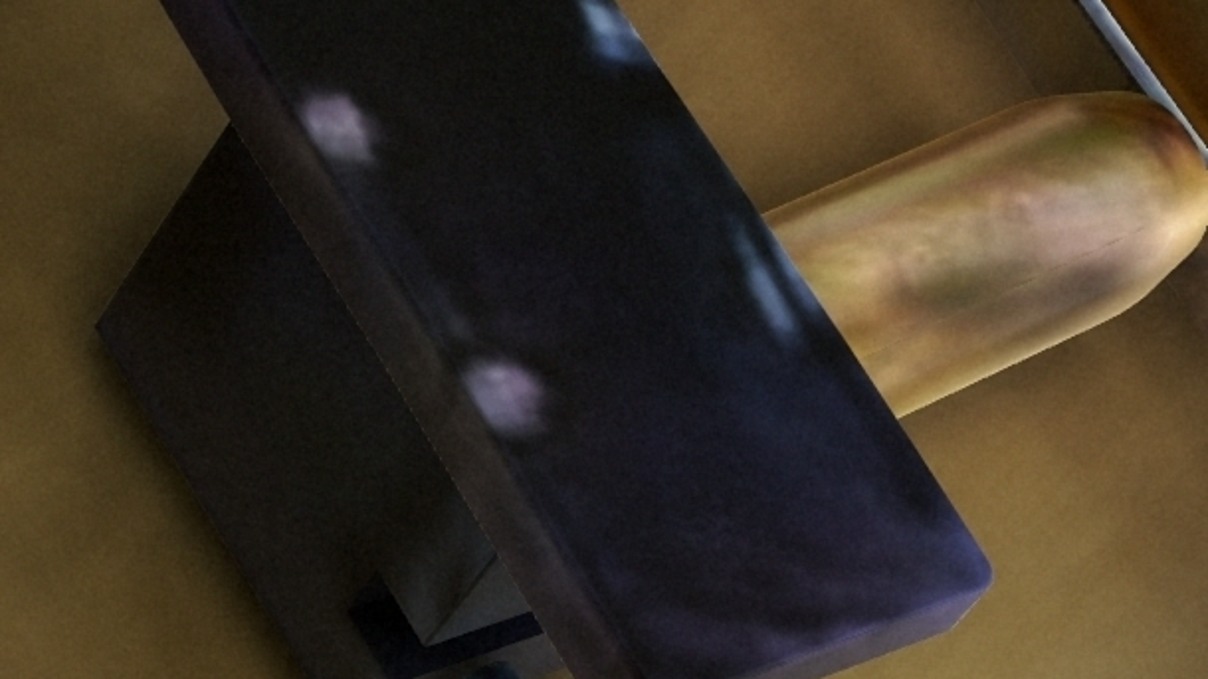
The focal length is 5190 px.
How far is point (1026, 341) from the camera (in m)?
0.556
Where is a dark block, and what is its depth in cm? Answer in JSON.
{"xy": [460, 109], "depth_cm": 50.4}
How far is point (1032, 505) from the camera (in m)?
0.572
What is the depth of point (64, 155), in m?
0.542
